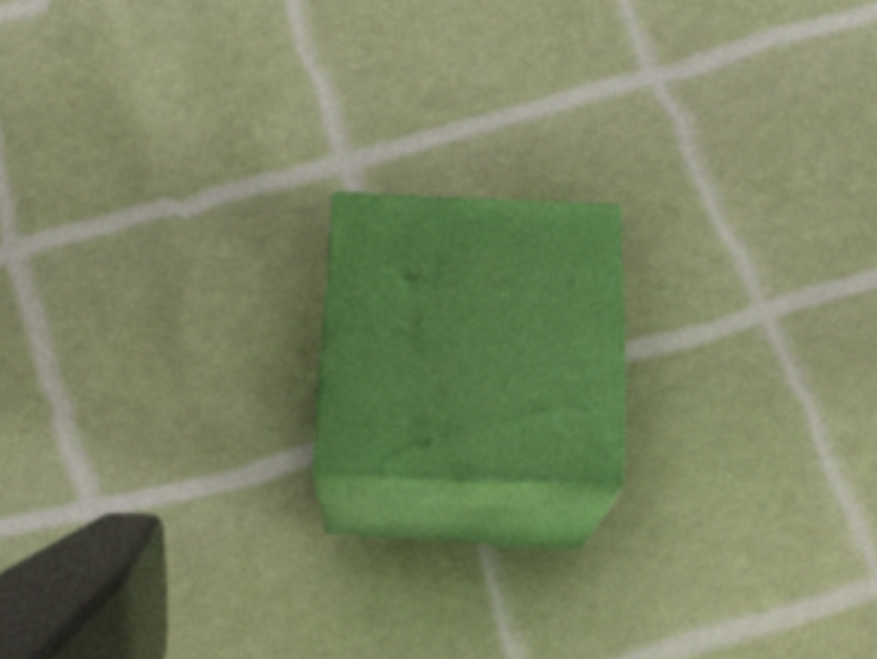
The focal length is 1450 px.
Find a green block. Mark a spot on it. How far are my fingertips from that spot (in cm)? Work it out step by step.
Where the fingertips would meet: at (541, 588), depth ≈ 10.6 cm
Green block: at (438, 381), depth ≈ 15.9 cm
Ahead = object depth − fingertip depth = 15.9 − 10.6 = 5.3 cm
Right of the fingertips ≈ -0.6 cm
Down from the fingertips ≈ -1.2 cm
Distance = √(ahead² + right² + down²) = √(5.3² + (-0.6)² + (-1.2)²) = 5.5 cm
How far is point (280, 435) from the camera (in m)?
0.19
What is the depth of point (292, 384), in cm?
19.3
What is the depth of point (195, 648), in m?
0.18
